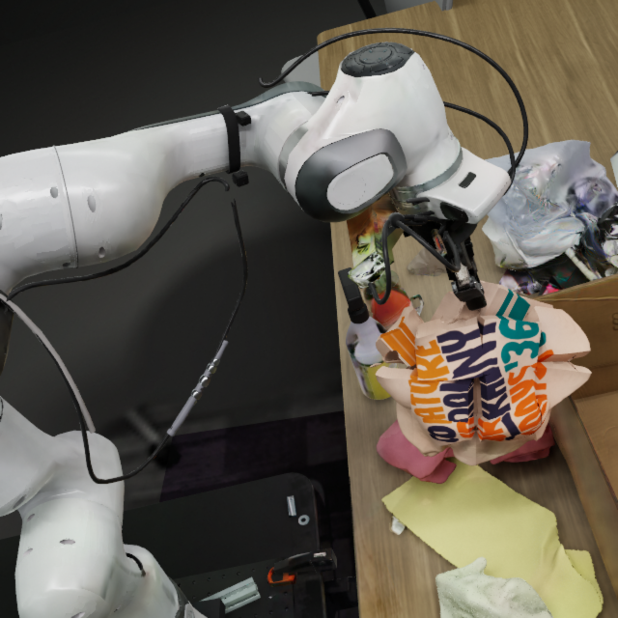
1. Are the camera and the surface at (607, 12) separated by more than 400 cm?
no
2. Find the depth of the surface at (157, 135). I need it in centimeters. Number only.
86.2
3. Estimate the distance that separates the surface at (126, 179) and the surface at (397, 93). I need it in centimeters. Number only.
26.2
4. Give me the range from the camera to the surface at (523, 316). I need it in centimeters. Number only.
111.5
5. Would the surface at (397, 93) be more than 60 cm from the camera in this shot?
yes
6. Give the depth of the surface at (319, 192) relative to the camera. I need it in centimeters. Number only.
84.7
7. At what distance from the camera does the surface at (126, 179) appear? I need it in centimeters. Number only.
78.2
